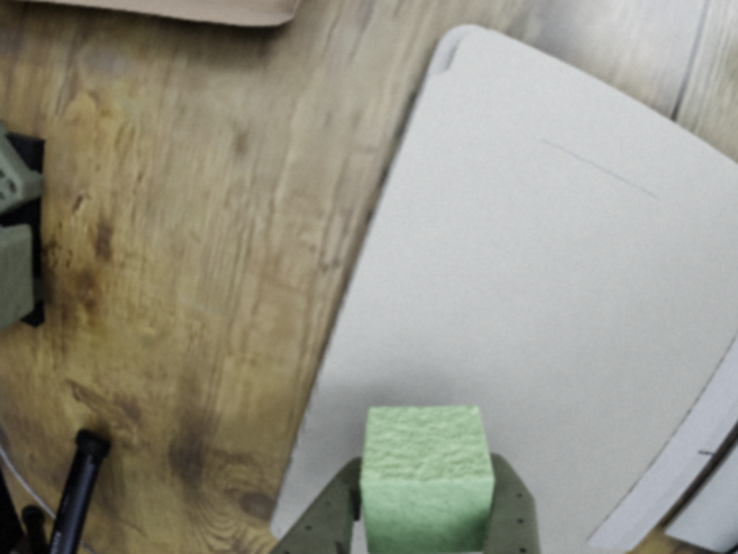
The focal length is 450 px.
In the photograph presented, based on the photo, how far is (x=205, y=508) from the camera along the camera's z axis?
0.788ft

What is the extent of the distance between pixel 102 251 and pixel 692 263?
26.4 centimetres

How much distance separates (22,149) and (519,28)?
0.747 ft

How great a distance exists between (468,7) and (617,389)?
171mm

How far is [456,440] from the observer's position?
116 mm

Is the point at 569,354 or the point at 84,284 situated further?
the point at 84,284

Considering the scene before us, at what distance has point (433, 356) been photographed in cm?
17.4

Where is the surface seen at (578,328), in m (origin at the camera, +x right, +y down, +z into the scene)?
(0.083, 0.022, 0.165)

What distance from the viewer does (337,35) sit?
0.148m

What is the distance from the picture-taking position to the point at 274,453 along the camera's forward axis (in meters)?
0.216

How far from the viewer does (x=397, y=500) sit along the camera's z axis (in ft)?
0.342

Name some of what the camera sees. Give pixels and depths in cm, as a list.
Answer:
- green cube (400, 499): 10.4 cm

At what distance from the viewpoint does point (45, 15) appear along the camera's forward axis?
0.151 m

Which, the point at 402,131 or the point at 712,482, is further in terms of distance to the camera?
the point at 712,482

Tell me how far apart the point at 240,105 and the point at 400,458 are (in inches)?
5.38

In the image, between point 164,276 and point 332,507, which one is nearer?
point 332,507

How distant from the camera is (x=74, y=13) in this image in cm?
15.0

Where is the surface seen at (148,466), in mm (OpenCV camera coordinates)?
(-135, 115, 233)
